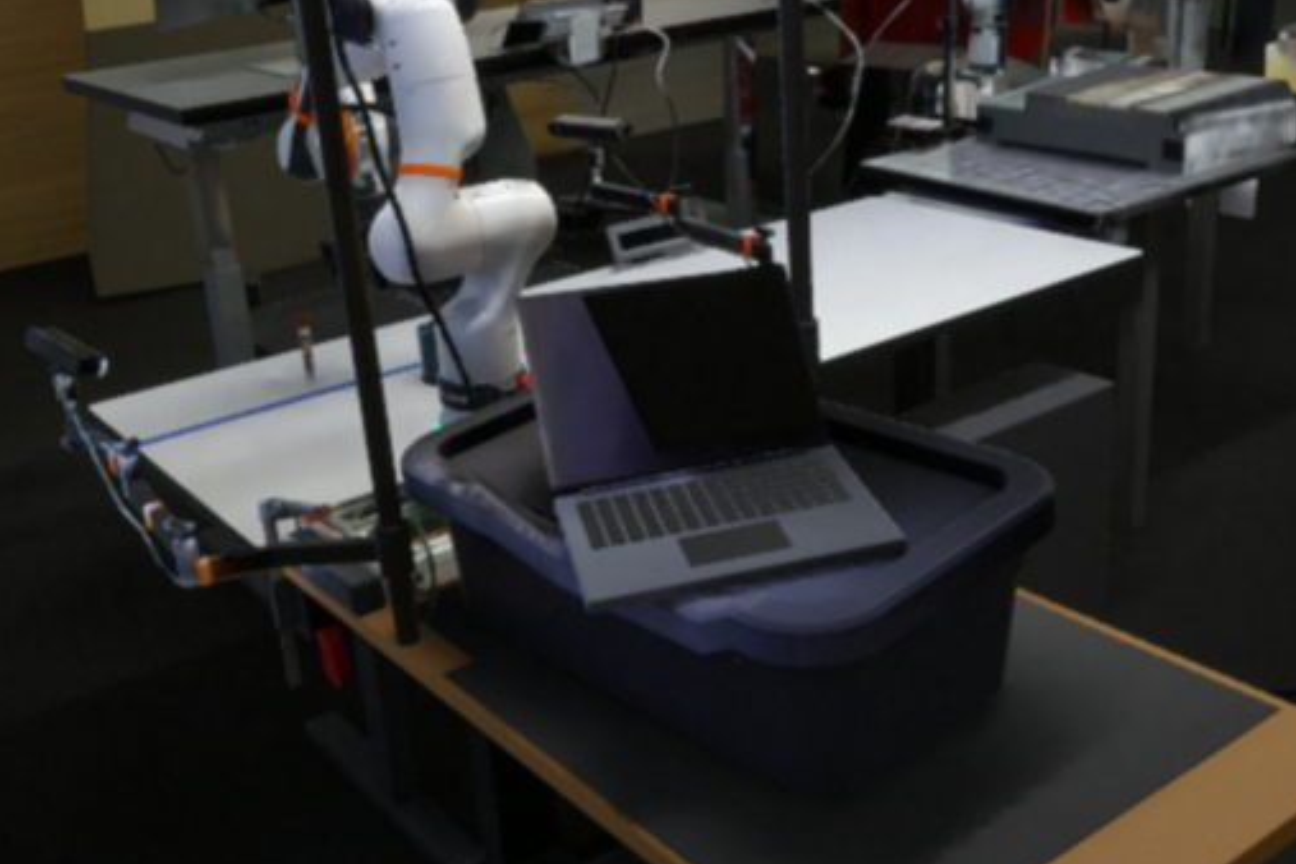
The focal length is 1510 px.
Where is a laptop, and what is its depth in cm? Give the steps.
Pixel: (660, 374)
Opposite edges: (544, 457), (817, 403)
Span in the image = √((817 - 544)² + (457 - 403)²) = 278 px
Real span ≈ 29.9 cm
Depth = focal length × real span / span in the image = 1510 × 29.9 / 278 = 162.4 cm
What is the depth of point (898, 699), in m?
1.398
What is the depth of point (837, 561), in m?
1.397
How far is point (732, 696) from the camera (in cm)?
141.9
